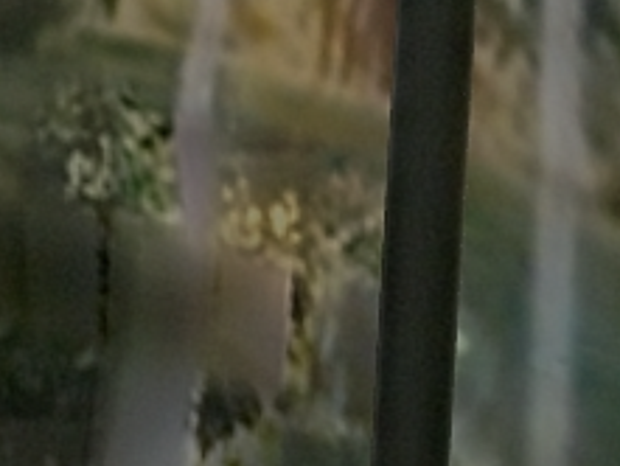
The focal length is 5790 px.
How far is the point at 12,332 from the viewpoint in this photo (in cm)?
187.9

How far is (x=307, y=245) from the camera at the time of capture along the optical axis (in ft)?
5.871

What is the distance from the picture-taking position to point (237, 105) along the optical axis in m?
1.801

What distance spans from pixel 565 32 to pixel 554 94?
0.062ft

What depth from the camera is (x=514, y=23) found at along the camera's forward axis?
173.4 cm

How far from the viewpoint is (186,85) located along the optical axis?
1.814 meters

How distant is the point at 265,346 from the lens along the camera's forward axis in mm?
1804

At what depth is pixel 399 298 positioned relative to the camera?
5.397ft

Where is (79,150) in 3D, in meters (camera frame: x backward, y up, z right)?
(-1.847, 0.026, -0.073)

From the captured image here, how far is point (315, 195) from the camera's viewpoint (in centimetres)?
178.5

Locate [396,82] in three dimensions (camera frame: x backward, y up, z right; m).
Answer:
(-1.635, 0.042, 0.025)

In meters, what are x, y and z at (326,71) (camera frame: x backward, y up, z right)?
(-1.780, 0.050, 0.005)

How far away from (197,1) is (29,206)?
0.324 feet

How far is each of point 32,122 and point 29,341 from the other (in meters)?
0.072

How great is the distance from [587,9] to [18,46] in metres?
0.227

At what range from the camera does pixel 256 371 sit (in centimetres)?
180.7
